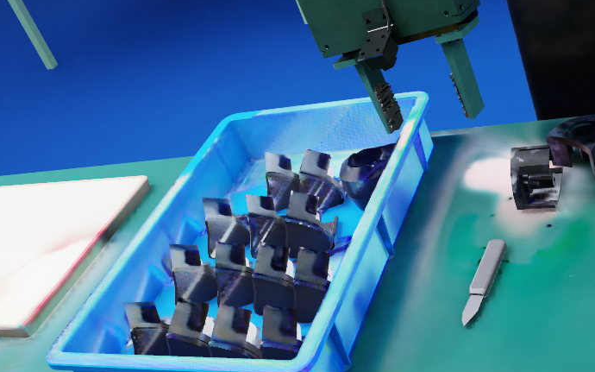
Distance from camera to the white board @ (41,240) minus distance to pixel (409,115): what is it?
Answer: Something like 0.187 metres.
Which is further off, the grey trimming knife @ (486,276) or pixel (424,135)?
Answer: Pixel (424,135), I'd say.
Pick the farther one: pixel (360,3) or pixel (510,210).
Answer: My answer is pixel (510,210).
how much deeper in the frame is pixel (554,109) than pixel (125,359)
Answer: About 0.285 metres.
the camera and pixel (68,346) more than 2 metres apart?
Answer: no
